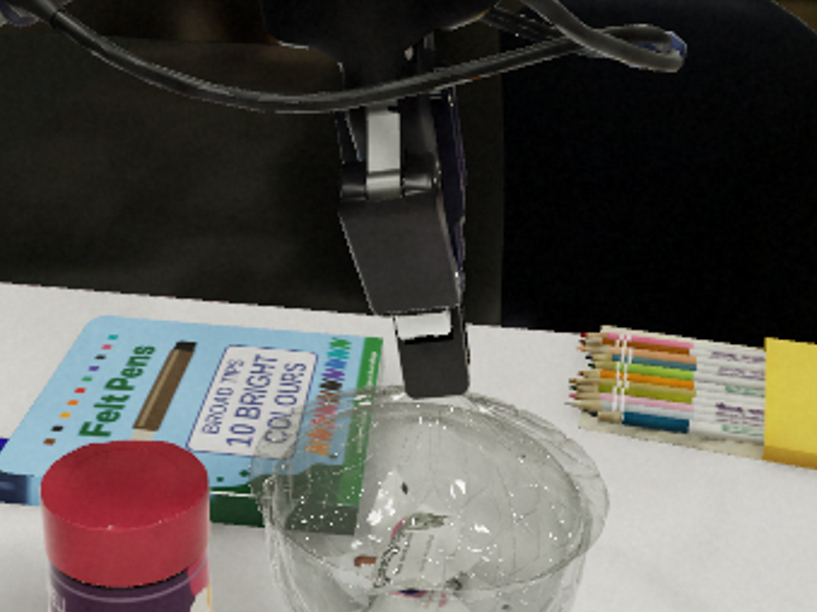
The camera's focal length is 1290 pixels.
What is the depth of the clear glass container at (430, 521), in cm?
44.2
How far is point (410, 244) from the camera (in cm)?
36.5
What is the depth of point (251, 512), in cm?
56.0
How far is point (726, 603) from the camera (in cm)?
51.6
